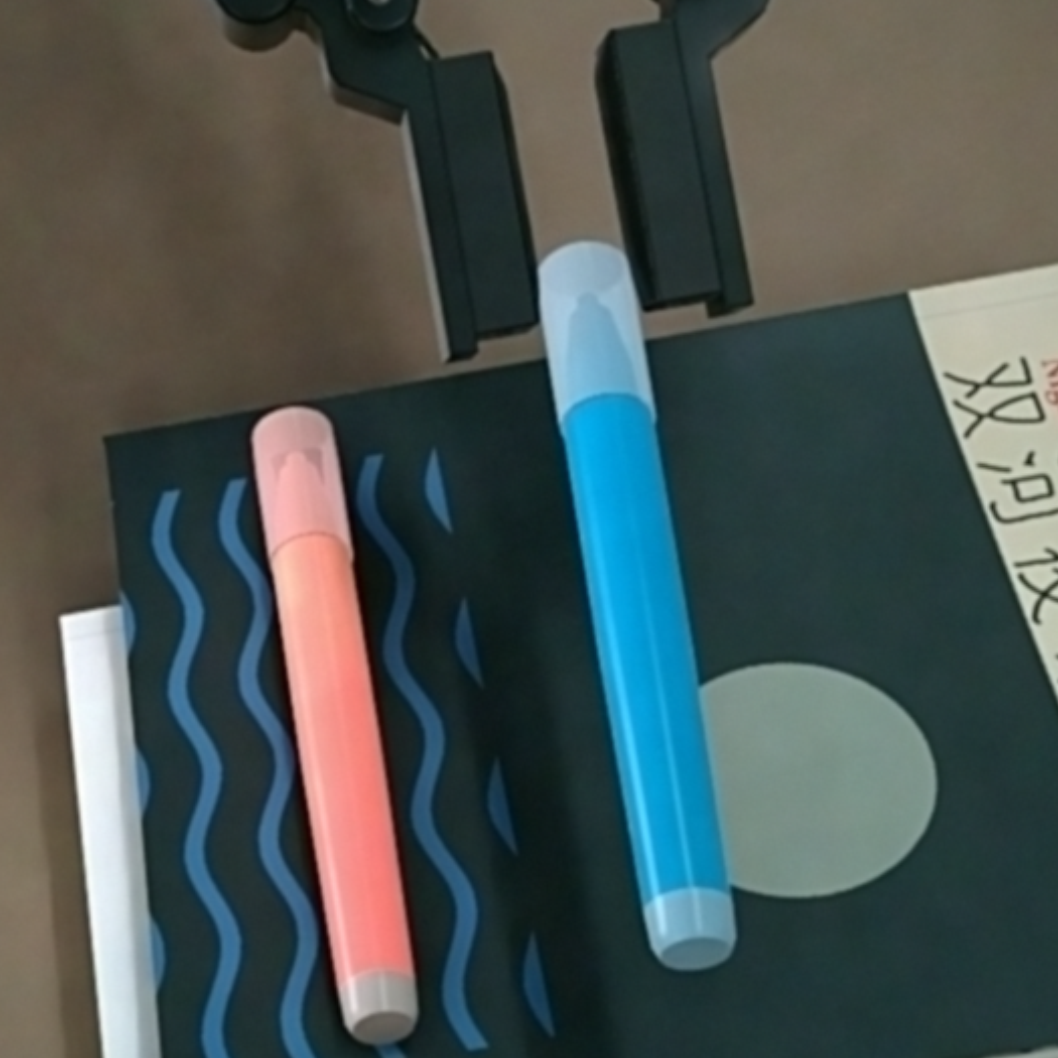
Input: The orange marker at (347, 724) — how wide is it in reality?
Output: 14 mm
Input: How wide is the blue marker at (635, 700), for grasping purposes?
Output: 14 mm
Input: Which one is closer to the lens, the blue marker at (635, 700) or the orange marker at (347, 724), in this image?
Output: the blue marker
